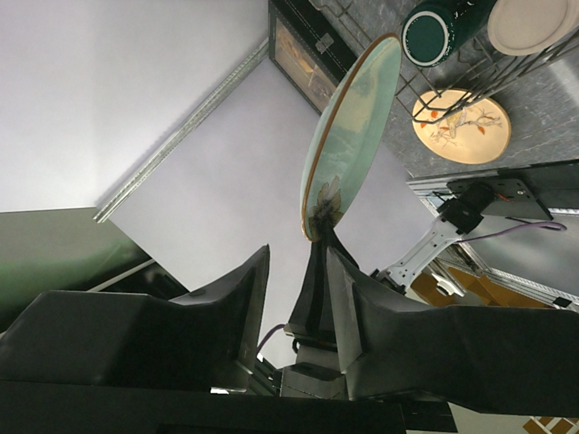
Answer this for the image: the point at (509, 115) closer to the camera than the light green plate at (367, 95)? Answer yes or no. No
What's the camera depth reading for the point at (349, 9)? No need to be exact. 46 centimeters
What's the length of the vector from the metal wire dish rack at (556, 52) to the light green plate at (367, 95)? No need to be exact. 21 centimeters
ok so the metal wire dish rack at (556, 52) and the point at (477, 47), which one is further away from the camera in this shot The point at (477, 47)
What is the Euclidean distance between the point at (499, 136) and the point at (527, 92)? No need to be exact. 8 centimeters
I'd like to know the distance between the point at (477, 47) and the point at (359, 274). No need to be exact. 48 centimeters
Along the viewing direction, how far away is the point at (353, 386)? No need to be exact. 9 centimeters
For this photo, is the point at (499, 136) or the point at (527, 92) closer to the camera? The point at (527, 92)
